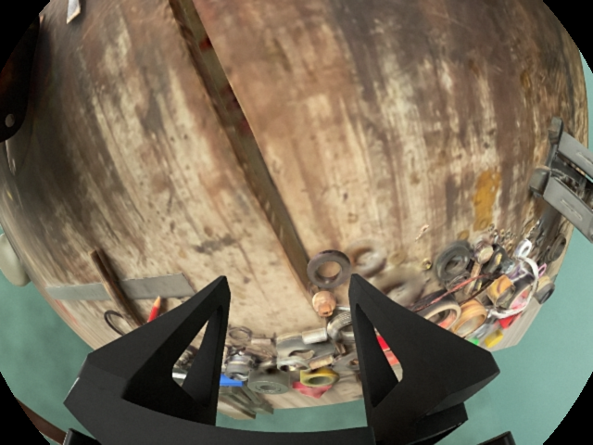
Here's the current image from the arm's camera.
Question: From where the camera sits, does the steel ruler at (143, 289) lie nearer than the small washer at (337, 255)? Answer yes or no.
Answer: No

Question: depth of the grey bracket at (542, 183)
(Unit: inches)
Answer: Roughly 4 inches from the viewpoint.

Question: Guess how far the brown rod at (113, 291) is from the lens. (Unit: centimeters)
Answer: The depth is 16 centimeters.

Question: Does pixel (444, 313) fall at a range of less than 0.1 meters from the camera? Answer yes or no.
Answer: No

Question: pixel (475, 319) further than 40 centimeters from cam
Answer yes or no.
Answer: No

